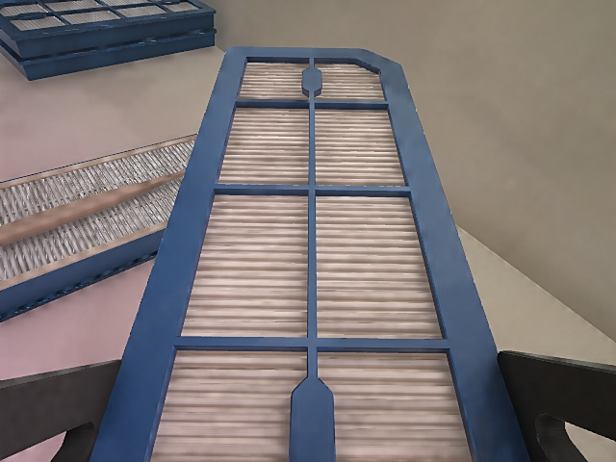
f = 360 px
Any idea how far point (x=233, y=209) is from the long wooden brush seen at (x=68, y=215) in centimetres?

13.0 cm.

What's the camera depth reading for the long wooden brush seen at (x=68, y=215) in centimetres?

19.3 cm.

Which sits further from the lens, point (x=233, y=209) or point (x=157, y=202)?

Point (x=157, y=202).

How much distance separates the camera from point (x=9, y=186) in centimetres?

21.0 cm.

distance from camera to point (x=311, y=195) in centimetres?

11.4 cm.

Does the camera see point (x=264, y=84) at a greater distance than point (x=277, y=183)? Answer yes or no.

Yes.

